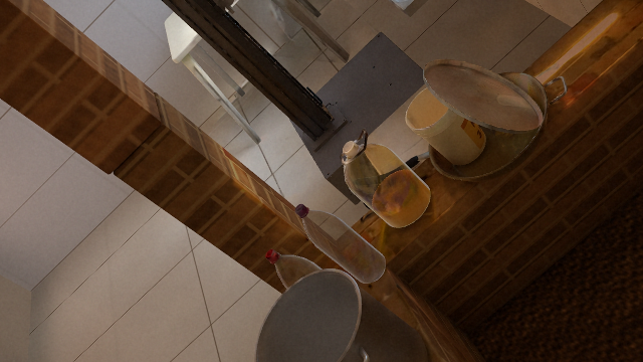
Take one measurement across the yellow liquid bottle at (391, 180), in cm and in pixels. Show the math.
True size ~ 16.2 cm
Opposite edges: (366, 206), (407, 165)
Size in the image = sqrt((407 - 366)**2 + (206 - 165)**2) = 58 px
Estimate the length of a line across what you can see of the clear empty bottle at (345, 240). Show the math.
True size ~ 9.8 cm
Opposite edges: (331, 258), (354, 230)
Size in the image = sqrt((354 - 331)**2 + (258 - 230)**2) = 36 px
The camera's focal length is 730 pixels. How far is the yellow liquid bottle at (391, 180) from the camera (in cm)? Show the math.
Depth = focal length * true size / size in the image = 730 * 16.2 / 58 = 203.9 cm
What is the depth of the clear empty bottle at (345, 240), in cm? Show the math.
Depth = focal length * true size / size in the image = 730 * 9.8 / 36 = 198.7 cm
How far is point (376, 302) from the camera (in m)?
1.72
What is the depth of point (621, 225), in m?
2.19
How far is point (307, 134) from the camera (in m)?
2.99
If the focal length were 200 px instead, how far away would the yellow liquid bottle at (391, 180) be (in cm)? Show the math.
Depth = focal length * true size / size in the image = 200 * 16.2 / 58 = 55.9 cm
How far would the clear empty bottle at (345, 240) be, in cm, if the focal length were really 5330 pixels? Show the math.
Depth = focal length * true size / size in the image = 5330 * 9.8 / 36 = 1450.9 cm
